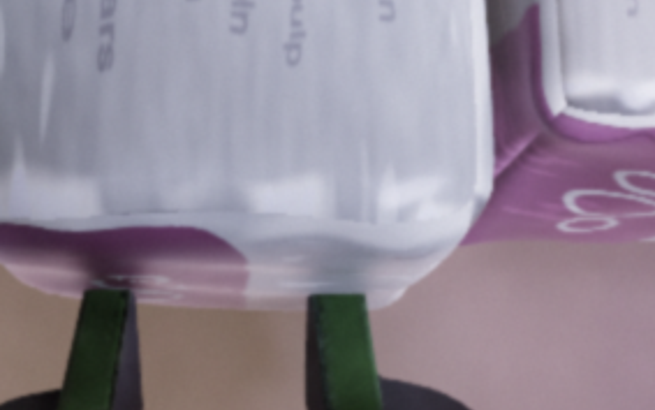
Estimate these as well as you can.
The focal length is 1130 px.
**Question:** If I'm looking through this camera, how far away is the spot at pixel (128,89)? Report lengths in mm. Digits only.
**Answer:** 119

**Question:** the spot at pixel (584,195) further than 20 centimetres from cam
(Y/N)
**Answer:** N

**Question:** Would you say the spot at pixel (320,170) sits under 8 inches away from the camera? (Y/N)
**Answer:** Y

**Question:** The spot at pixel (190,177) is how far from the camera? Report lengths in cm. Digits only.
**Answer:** 11.8

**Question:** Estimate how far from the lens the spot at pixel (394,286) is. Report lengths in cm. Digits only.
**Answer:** 15.6

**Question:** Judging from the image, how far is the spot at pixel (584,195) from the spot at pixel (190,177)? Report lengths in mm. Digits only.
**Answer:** 65

